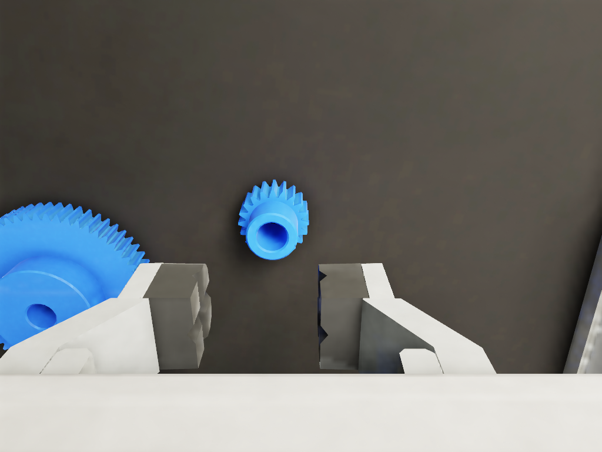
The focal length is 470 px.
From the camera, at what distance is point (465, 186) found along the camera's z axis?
153mm

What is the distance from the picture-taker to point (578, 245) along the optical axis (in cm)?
16.2

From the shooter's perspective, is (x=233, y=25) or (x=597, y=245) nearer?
(x=233, y=25)

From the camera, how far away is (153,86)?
0.140 metres

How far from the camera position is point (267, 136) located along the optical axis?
146mm

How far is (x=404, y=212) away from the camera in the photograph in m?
0.157

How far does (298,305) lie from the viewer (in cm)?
17.1

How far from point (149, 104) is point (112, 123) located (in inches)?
0.53

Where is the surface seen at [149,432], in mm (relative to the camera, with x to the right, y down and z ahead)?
(-16, 22, 50)

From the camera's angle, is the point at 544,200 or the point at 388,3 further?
the point at 544,200

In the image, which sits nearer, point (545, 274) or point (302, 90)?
point (302, 90)

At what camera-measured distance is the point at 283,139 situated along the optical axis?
14.7 cm

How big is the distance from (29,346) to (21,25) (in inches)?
4.02

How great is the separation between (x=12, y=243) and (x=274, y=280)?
0.086 meters

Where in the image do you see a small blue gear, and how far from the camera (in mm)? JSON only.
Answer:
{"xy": [266, 247], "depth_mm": 141}

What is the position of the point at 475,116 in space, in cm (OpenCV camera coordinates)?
(5.4, -3.4, 14.4)

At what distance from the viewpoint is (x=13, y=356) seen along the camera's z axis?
0.074m

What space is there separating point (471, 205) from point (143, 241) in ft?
0.366
